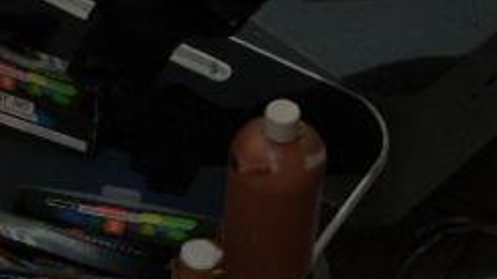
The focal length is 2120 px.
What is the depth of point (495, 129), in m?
2.137
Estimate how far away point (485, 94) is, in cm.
205.9
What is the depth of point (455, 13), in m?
2.000
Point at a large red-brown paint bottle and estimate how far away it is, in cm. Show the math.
Location: (294, 186)
Opposite edges: (224, 202), (319, 211)
Size in pixels = sqrt((319 - 224)^2 + (211 - 202)^2) = 95 px
Real size ≈ 7.7 cm
Depth = focal length * real size / size in pixels = 2120 * 7.7 / 95 = 171.8 cm
